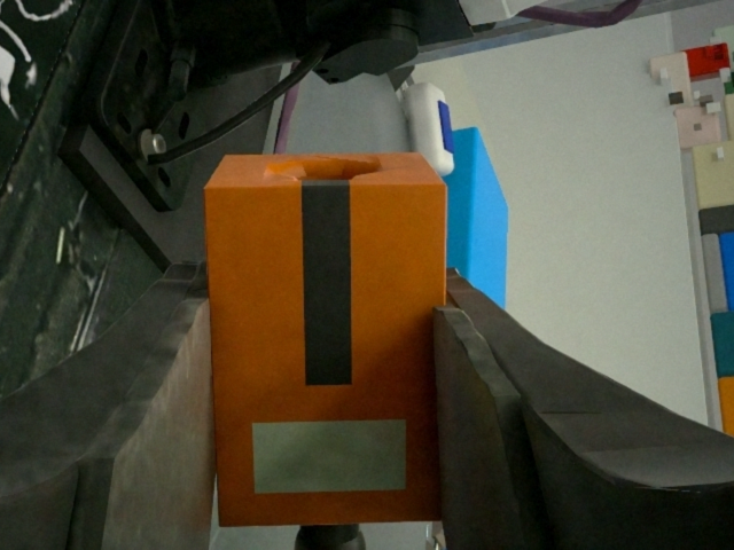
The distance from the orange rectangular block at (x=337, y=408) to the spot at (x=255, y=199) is three centimetres.
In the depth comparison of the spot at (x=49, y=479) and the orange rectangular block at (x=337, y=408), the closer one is the spot at (x=49, y=479).
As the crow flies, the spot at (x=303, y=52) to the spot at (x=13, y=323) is seventeen centimetres.
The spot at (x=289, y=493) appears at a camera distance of thirteen centimetres.
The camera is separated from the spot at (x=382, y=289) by thirteen centimetres.
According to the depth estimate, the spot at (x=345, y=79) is forty-eight centimetres from the camera.
